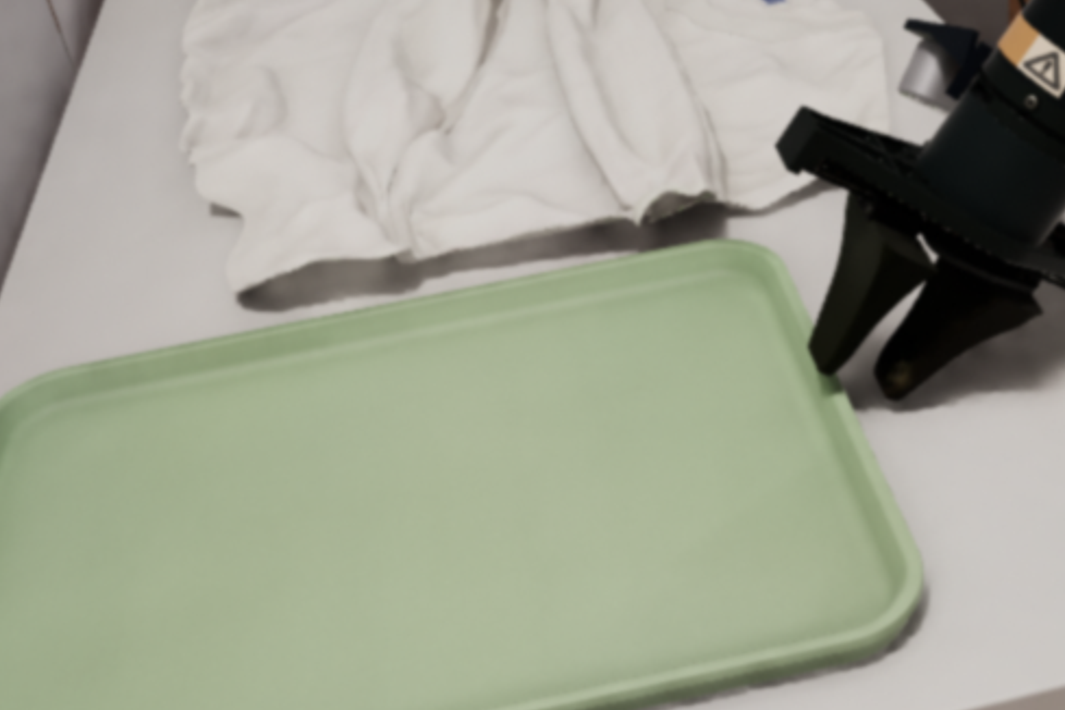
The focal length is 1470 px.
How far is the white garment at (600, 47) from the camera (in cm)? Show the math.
True size: about 41.9 cm
Edges: (189, 114), (842, 8)
Apparent size = sqrt((842 - 189)^2 + (114 - 8)^2) = 662 px
Distance = focal length * true size / apparent size = 1470 * 41.9 / 662 = 93.0 cm
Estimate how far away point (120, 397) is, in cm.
68.3
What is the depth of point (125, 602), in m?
0.566
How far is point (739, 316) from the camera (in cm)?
67.5
